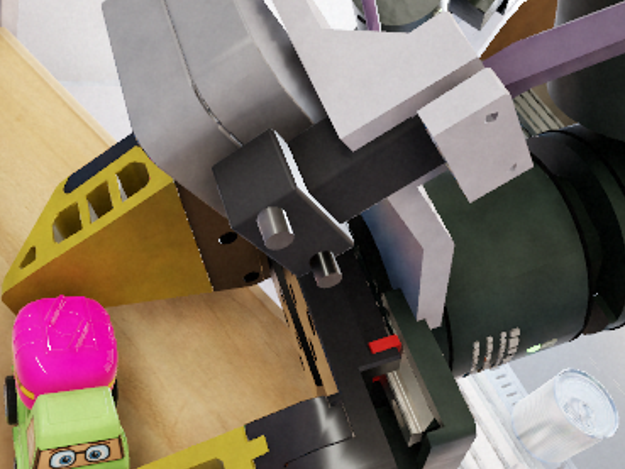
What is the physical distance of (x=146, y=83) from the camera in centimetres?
9.7

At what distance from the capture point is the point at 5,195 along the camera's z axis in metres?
0.229

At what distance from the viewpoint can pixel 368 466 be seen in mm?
120

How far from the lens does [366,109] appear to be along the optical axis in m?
0.090

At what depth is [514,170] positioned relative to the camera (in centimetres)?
9.6

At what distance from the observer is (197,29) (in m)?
0.096

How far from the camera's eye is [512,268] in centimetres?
15.4

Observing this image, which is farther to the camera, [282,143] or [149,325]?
[149,325]

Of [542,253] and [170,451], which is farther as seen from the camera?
[170,451]

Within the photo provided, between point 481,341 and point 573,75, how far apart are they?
65 mm

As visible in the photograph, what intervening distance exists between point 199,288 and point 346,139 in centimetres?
13.0

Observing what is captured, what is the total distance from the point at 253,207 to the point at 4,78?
8.72 inches

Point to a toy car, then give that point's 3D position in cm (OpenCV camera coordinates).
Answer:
(60, 341), at (-6.6, 2.8, 16.3)

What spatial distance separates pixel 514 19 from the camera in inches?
55.70

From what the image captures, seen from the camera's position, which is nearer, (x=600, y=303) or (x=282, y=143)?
(x=282, y=143)

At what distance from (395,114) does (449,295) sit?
0.238ft

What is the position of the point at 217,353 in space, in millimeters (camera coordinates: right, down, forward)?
(-33, 41, 221)

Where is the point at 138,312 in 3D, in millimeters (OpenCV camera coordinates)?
(-61, 27, 219)

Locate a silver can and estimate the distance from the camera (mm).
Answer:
(542,432), 668 mm
